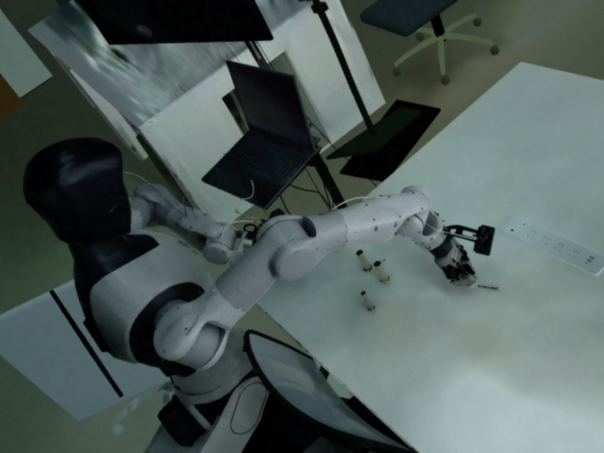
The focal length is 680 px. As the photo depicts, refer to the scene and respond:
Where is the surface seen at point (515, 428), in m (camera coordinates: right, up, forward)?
(0.431, -0.408, 1.360)

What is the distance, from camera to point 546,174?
1.833 m

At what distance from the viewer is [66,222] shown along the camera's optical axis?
138.9cm

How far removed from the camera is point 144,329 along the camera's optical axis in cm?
148.7

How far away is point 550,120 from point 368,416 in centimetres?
100.5

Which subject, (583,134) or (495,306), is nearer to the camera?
(495,306)

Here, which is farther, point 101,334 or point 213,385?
point 213,385

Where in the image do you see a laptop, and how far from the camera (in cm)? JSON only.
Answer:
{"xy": [268, 100], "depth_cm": 208.3}

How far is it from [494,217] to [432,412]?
59.0cm

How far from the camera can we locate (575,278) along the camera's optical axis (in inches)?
61.19

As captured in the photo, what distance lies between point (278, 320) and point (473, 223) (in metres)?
0.591

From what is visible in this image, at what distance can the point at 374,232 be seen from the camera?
4.731ft

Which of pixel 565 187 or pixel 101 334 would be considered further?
pixel 565 187

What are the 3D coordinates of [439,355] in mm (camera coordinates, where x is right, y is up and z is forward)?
(317, -299, 1560)

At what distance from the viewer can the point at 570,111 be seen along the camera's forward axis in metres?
1.976

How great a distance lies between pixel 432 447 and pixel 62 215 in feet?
2.926

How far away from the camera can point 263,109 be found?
2142 millimetres

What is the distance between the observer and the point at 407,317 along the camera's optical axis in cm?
168.0
